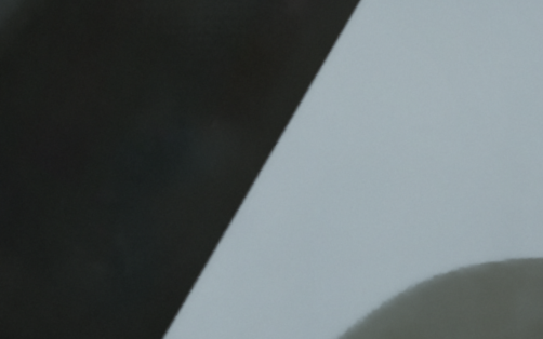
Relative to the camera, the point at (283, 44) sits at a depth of 41.8 in.
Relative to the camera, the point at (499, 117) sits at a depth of 7.3 in.
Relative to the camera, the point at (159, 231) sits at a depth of 38.2 in.
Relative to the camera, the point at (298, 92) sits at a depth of 40.7 in.
